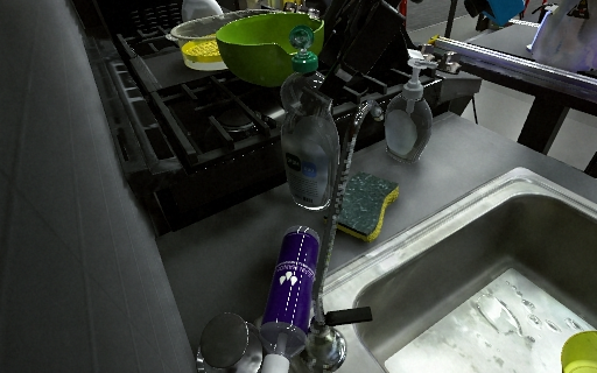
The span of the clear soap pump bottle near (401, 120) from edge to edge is 7.9 centimeters.
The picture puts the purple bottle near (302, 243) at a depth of 38.9 centimeters.
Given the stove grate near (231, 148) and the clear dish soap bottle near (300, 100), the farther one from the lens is the stove grate.
